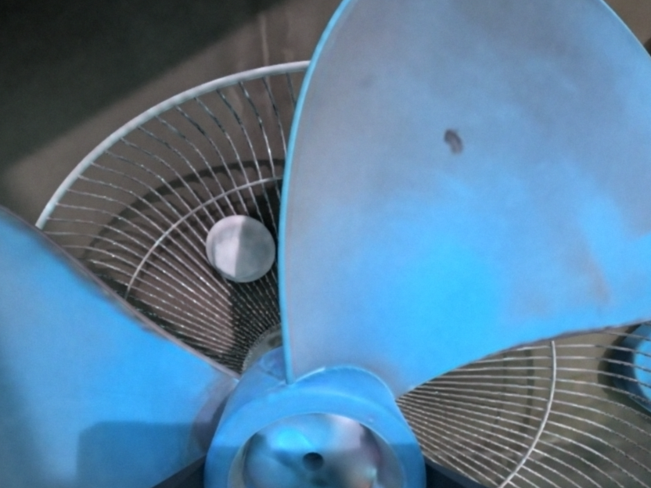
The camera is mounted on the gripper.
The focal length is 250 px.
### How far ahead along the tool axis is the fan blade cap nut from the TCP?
It's 59 mm.

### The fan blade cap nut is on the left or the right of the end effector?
Easy: left.

